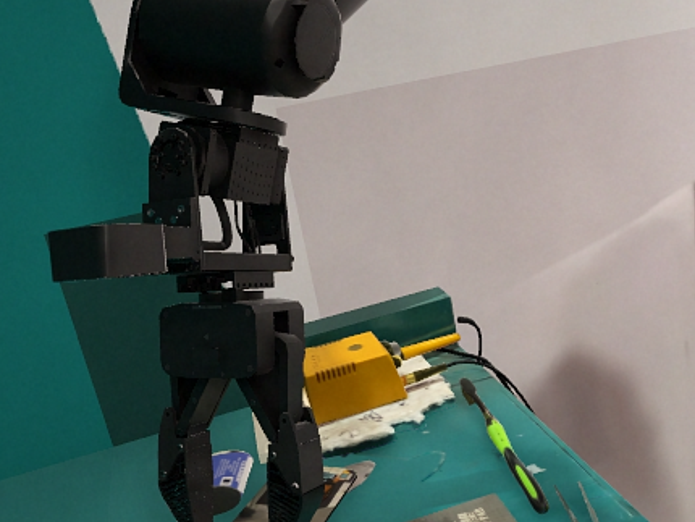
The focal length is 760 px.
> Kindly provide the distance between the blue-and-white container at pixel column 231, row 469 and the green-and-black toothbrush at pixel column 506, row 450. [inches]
Roughly 8.2 in.
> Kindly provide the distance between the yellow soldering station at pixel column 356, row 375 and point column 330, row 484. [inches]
Roughly 4.0 in.
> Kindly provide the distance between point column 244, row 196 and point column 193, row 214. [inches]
Roughly 2.1 in.
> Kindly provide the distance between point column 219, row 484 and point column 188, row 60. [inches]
Roughly 11.9 in.
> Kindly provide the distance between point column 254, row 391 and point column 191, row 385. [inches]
Roughly 2.3 in.
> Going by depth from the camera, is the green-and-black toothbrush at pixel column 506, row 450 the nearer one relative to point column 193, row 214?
No.
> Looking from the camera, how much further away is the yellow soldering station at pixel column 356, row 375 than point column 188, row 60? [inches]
5.5 in.
